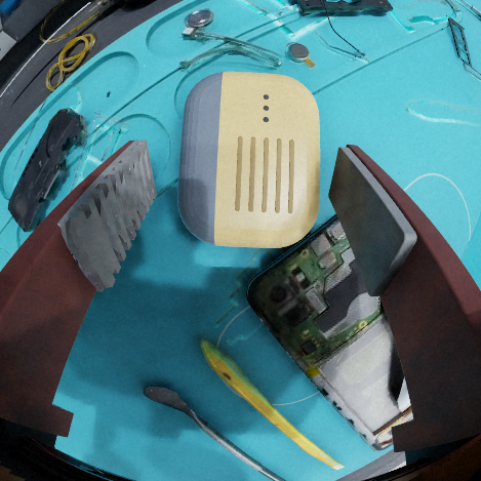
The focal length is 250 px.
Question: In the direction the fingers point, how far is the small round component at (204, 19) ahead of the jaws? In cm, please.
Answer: 6.5cm from the fingertips.

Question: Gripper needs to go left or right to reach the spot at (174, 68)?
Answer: That's left.

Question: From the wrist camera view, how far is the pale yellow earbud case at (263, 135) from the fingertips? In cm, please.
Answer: About 1.2cm.

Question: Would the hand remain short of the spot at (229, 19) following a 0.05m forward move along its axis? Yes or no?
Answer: Yes

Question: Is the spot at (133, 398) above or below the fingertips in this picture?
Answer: In the picture, the spot at (133, 398) is below the fingertips.

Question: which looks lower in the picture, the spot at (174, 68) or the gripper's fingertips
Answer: The gripper's fingertips are lower in the picture.

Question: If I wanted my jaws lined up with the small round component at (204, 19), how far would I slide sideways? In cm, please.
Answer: I'd say 2.0cm to the left.

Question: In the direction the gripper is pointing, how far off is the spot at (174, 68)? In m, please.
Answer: Estimated 0.046m.

